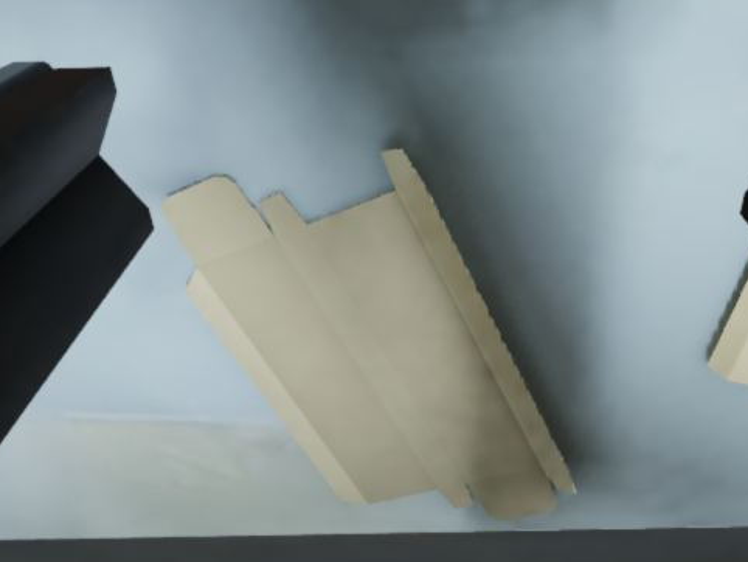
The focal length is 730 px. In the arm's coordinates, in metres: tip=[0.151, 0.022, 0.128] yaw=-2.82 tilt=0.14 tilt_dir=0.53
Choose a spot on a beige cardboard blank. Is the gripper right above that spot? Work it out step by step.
Beige cardboard blank: pixel (353, 385)
Going straight down, the gripper lands at: (479, 6)
Offset right in the image ~ -0.038 m
Offset up in the image ~ -0.108 m
Image right, in the arm's axes = (cos(yaw), sin(yaw)) = (cos(-2.82), sin(-2.82)) = (-0.949, -0.316)
Image up, in the arm's axes = (-sin(yaw), cos(yaw)) = (0.316, -0.949)
Move = offset right * image right + offset up * image up = -0.038 * (-0.949, -0.316) + (-0.108) * (0.316, -0.949) = (0.002, 0.115) m
Goal = tip + move = (0.151, 0.022) + (0.002, 0.115) = (0.153, 0.137) m
Length of the move = sqrt(0.002**2 + 0.115**2) = 0.115 m
Lined up (within 0.02 m)? 0.115 >= 0.02, so no
